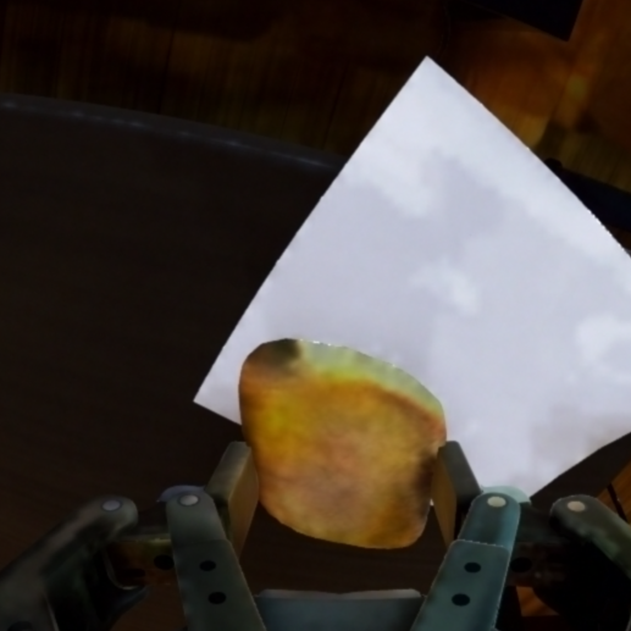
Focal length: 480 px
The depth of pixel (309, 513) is 16.0 centimeters.
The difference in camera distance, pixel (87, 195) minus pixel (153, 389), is -5.1 centimeters.
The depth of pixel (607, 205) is 72.0 centimeters.
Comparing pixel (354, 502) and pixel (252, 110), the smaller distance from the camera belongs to pixel (354, 502).
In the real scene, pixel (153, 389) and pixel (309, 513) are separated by 9.4 centimeters, point to point.
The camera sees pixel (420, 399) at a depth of 12.6 centimeters.
